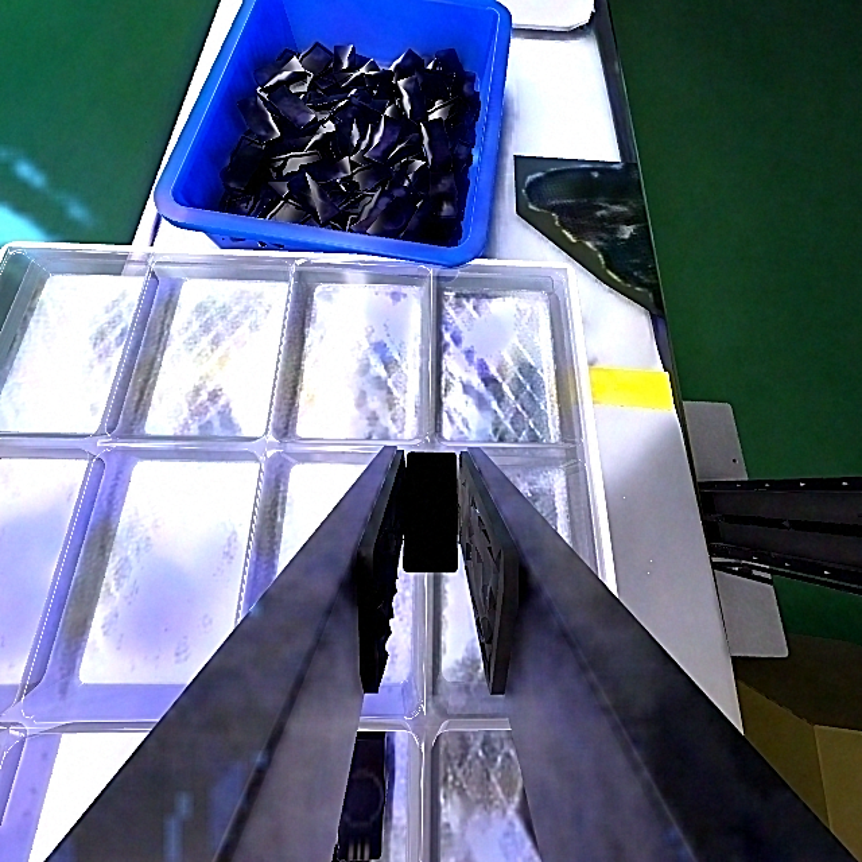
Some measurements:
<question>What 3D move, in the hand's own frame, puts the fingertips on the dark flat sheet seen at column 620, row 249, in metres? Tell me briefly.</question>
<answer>Looks like 0.127 metres right, 0.113 metres up and 0.121 metres forward.</answer>
